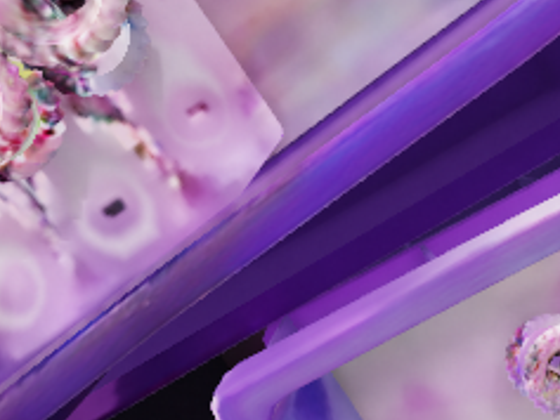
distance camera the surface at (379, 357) 32.3 centimeters
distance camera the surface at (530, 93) 39.0 centimeters
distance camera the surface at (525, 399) 31.2 centimeters
